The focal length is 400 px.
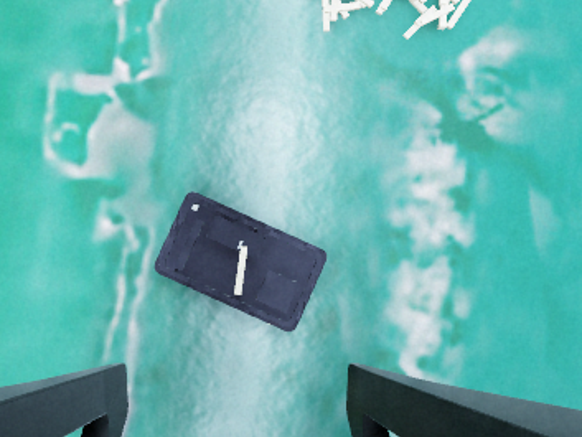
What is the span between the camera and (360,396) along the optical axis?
3.72 inches

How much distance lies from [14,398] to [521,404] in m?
0.07

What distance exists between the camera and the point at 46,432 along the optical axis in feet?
0.20

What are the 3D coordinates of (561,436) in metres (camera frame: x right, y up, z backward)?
(0.026, -0.021, -0.042)

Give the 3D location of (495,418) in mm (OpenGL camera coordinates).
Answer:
(23, -23, -49)

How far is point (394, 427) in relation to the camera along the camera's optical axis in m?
0.07

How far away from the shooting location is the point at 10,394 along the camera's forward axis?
5.5 cm

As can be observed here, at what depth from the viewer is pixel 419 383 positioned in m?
0.07

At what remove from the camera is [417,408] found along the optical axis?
67mm

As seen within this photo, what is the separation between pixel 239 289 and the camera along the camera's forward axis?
17.1 centimetres

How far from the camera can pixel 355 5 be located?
0.630ft

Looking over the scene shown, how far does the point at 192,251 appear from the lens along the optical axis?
0.567ft

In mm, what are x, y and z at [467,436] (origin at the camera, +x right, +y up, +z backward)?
(22, -28, -53)
